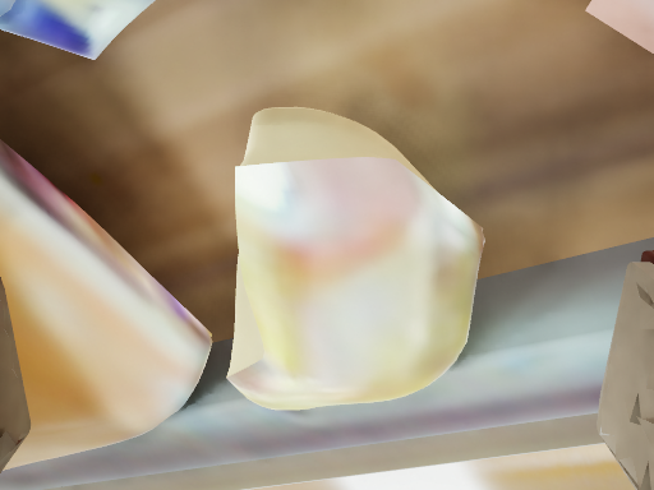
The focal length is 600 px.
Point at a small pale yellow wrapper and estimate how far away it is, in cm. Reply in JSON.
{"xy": [325, 192], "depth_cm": 8.5}
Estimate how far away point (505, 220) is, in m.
0.137
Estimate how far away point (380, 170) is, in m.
0.088
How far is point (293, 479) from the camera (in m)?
0.174
